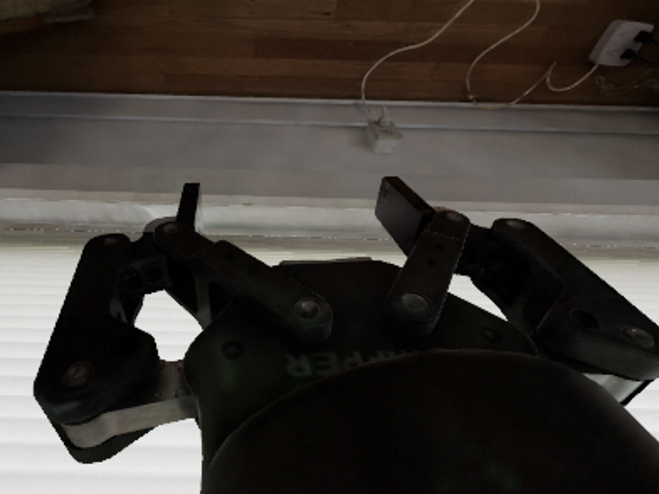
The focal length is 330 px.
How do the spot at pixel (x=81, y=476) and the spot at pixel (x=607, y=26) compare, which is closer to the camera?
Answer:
Closer: the spot at pixel (x=81, y=476)
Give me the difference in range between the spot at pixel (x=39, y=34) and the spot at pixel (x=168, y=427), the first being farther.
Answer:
The gap is 53.2 cm.
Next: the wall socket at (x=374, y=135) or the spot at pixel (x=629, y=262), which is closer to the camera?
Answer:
The spot at pixel (x=629, y=262) is closer.
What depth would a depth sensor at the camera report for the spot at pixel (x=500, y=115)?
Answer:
That's 118.8 cm.
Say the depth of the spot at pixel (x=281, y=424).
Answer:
It's 4.5 cm away.
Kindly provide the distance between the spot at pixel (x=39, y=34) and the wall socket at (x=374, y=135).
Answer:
Roughly 103.2 cm in a straight line.
